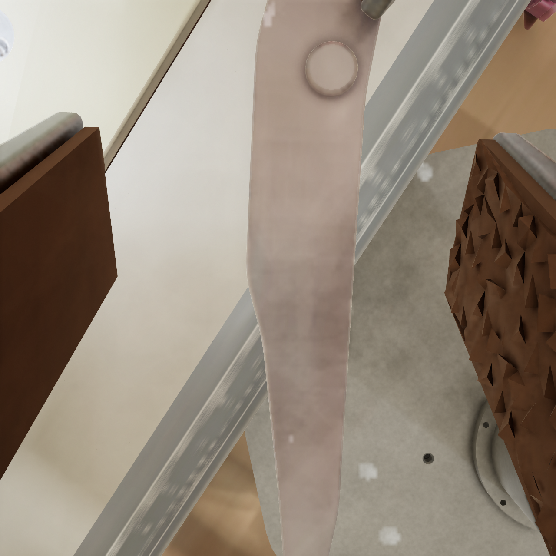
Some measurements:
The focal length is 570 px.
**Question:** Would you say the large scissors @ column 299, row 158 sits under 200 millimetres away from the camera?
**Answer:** yes

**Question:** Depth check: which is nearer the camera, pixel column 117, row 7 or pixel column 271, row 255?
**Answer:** pixel column 271, row 255

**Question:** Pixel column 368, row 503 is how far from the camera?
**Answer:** 630 millimetres

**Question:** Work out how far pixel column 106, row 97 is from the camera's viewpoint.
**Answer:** 248 millimetres

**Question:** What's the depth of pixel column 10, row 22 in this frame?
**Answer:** 247 millimetres

